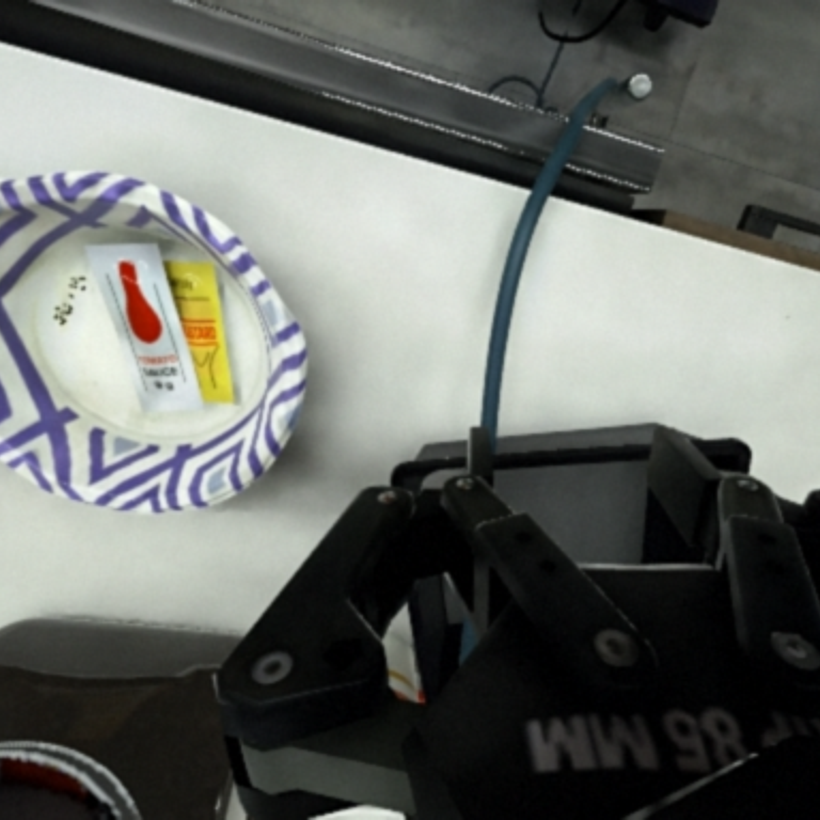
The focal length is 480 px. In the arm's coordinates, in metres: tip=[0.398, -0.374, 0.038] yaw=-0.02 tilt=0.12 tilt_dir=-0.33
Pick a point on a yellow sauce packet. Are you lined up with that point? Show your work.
Yellow sauce packet: at (210, 353)
Where the gripper would land: (513, 362)
Offset right in the picture ≈ -0.152 m
Offset up in the picture ≈ 0.010 m
Picture right, in the arm's axes = (cos(yaw), sin(yaw)) = (cos(-0.02), sin(-0.02)) = (1.000, -0.020)
Picture up, in the arm's axes = (-sin(yaw), cos(yaw)) = (0.020, 1.000)
Move = offset right × picture right + offset up × picture up = -0.152 × (1.000, -0.020) + 0.010 × (0.020, 1.000) = (-0.152, 0.013) m
Goal = tip + move = (0.398, -0.374) + (-0.152, 0.013) = (0.246, -0.361) m
Length of the move = √((-0.152)² + 0.013²) = 0.153 m
Lined up (within 0.02 m)? 0.153 ≥ 0.02, so no
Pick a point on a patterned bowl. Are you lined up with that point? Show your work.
Patterned bowl: at (22, 340)
Where the gripper would land: (513, 362)
Offset right in the picture ≈ -0.231 m
Offset up in the picture ≈ 0.018 m
Picture right, in the arm's axes = (cos(yaw), sin(yaw)) = (cos(-0.02), sin(-0.02)) = (1.000, -0.020)
Picture up, in the arm's axes = (-sin(yaw), cos(yaw)) = (0.020, 1.000)
Move = offset right × picture right + offset up × picture up = -0.231 × (1.000, -0.020) + 0.018 × (0.020, 1.000) = (-0.231, 0.023) m
Goal = tip + move = (0.398, -0.374) + (-0.231, 0.023) = (0.167, -0.351) m
Length of the move = √((-0.231)² + 0.023²) = 0.232 m
Lined up (within 0.02 m)? 0.232 ≥ 0.02, so no
